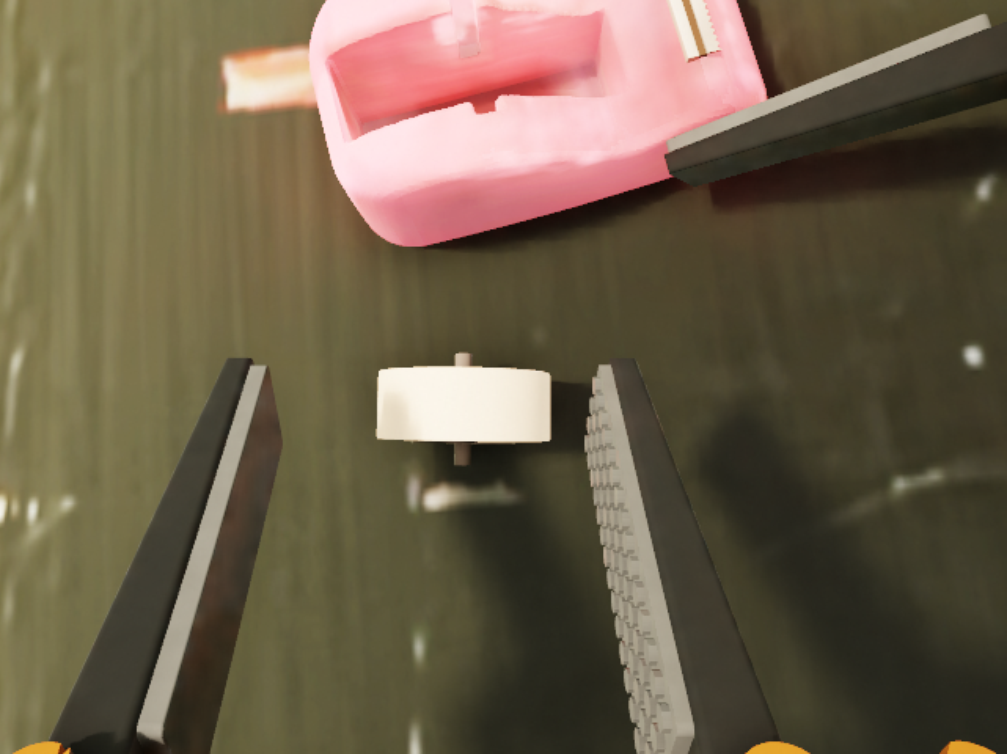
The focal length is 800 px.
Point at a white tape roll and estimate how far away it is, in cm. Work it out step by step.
Position in the image: (478, 412)
Endpoints: (377, 404), (549, 404)
Span in pixels = 549 − 377 = 172 px
Real span ≈ 3.8 cm
Depth = focal length × real span ÷ span in pixels = 800 × 3.8 ÷ 172 = 17.7 cm
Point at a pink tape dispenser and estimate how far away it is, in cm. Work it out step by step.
Position in the image: (468, 52)
Endpoints: (323, 128), (741, 17)
Span in pixels = √((741 − 323)² + (128 − 17)²) = 432 px
Real span ≈ 9.7 cm
Depth = focal length × real span ÷ span in pixels = 800 × 9.7 ÷ 432 = 18.0 cm
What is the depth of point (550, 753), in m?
0.191
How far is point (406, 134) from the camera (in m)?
0.169
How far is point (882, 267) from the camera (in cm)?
19.9
